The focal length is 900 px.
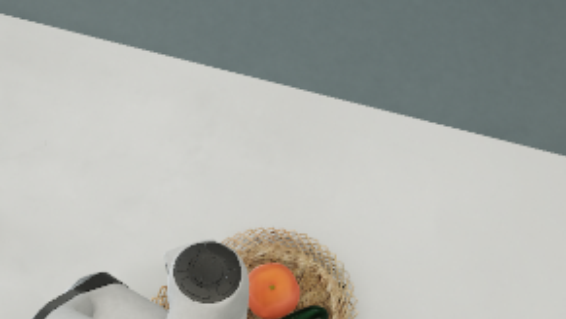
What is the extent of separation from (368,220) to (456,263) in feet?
0.464

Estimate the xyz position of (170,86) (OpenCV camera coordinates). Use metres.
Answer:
(-0.173, -0.112, 1.388)

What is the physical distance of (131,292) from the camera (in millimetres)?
940

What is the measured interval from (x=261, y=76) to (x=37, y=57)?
933 mm

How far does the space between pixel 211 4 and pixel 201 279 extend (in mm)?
1547

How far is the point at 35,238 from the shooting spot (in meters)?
1.274

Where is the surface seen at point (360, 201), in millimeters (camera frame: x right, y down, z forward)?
(116, 62, 1329)

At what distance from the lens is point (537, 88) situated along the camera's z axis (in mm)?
2307

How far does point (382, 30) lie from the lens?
2350 mm

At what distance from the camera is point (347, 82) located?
2277mm

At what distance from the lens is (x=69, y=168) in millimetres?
1321

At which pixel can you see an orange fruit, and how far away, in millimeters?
[269, 290], 1203 millimeters

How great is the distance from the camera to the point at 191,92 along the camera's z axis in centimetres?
138.6

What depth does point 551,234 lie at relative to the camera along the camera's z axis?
1.327 metres

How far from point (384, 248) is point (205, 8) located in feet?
3.983
